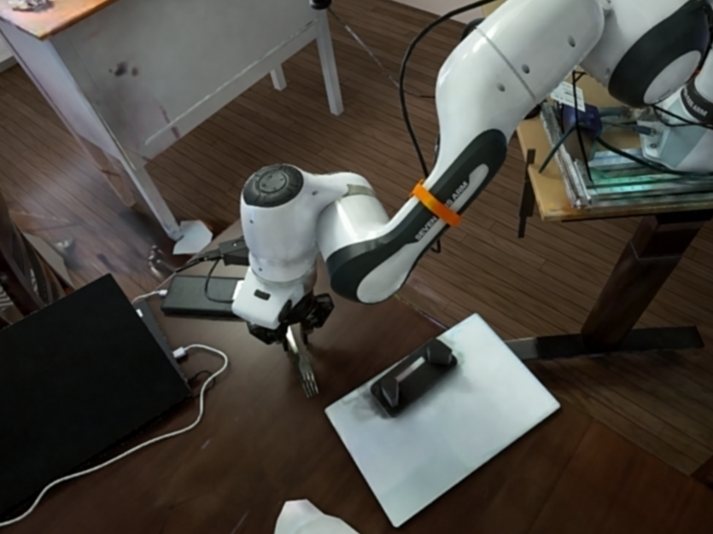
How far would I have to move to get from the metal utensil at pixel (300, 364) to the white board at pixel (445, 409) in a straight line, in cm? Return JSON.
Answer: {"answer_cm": 24.6}
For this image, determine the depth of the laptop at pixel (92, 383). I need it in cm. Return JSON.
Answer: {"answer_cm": 77.8}
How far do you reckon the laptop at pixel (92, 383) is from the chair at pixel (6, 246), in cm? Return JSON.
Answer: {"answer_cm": 32.0}
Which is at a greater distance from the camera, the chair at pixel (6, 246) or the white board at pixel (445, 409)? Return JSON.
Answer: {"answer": "chair"}
